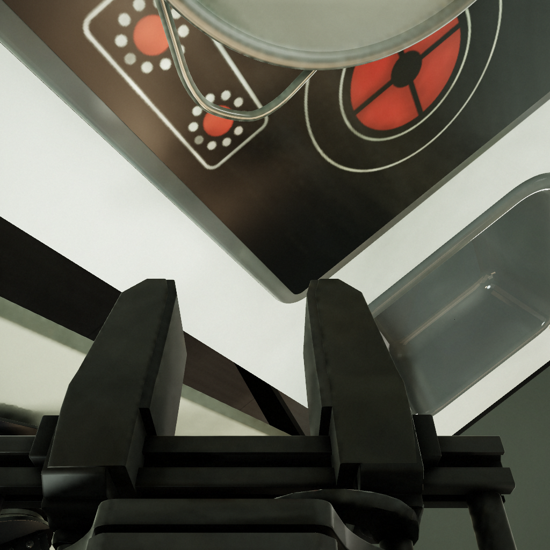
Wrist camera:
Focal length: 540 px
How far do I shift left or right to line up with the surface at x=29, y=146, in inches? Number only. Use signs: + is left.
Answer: +2.6
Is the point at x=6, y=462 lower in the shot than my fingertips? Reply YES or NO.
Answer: YES
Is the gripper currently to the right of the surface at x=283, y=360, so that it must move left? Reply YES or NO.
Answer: NO
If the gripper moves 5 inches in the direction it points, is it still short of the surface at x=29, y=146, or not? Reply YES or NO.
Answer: NO
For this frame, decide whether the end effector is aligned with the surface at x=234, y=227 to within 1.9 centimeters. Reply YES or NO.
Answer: NO
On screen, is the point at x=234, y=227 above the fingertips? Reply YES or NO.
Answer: YES
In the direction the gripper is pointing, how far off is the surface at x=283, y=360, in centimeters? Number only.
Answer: 10.2
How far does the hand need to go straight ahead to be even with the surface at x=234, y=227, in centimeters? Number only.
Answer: 8.1
